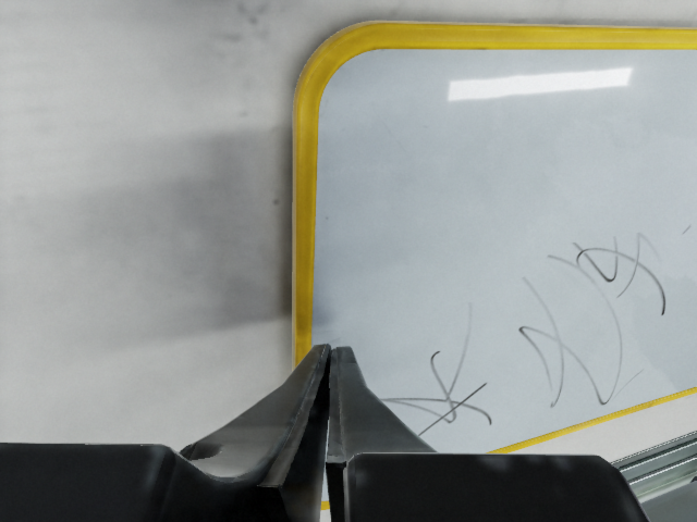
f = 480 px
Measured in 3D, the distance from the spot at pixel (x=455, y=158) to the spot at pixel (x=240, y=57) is 0.068 meters.
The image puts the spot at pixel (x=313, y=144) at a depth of 0.125 meters.
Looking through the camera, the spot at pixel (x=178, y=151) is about 0.121 meters away.
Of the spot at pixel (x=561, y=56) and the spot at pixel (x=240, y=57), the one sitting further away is the spot at pixel (x=561, y=56).
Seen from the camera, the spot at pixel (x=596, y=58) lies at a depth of 0.143 meters.
